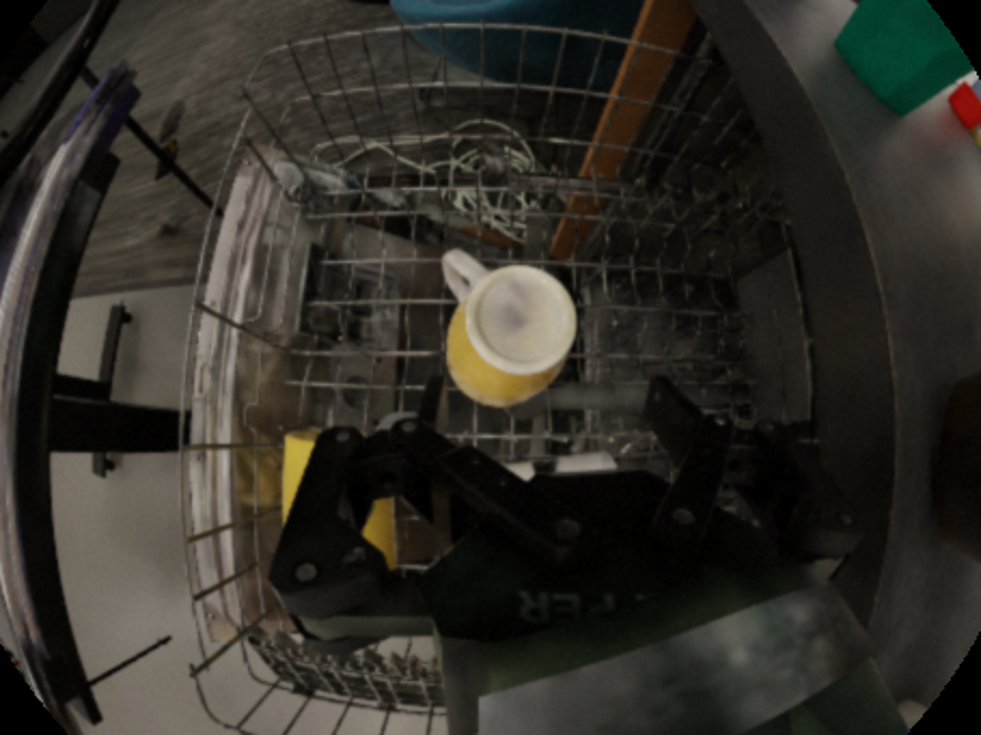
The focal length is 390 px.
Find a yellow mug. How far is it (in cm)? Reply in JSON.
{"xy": [512, 328], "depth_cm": 21.4}
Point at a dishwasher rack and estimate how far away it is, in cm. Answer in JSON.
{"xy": [772, 300], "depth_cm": 30.9}
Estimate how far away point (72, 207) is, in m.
0.169
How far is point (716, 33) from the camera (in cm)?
14.4
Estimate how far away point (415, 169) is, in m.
1.043
